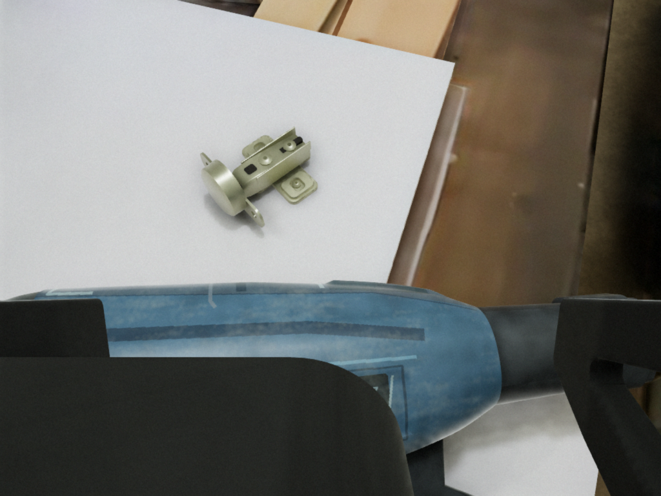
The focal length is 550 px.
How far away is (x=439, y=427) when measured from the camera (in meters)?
0.211

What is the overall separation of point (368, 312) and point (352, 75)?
21.5 cm

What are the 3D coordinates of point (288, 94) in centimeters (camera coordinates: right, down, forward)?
(-2.8, -10.3, 36.8)

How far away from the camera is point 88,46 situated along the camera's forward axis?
1.276 ft

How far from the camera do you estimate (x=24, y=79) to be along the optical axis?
0.374 meters

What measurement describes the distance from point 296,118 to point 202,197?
82 mm

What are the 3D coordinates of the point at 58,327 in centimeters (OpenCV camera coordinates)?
(-4.4, 1.3, 8.9)

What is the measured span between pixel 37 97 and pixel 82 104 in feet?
0.106

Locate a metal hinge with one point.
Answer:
(284,162)

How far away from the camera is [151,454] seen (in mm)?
21

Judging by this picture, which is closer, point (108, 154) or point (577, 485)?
point (577, 485)

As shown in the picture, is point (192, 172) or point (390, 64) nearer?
point (192, 172)

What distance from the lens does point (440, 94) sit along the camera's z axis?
36.8 centimetres

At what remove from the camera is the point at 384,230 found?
1.046 ft

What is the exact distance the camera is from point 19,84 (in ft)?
1.222

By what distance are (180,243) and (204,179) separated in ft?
0.129

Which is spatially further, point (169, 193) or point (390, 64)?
point (390, 64)

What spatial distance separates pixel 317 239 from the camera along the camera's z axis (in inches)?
12.45
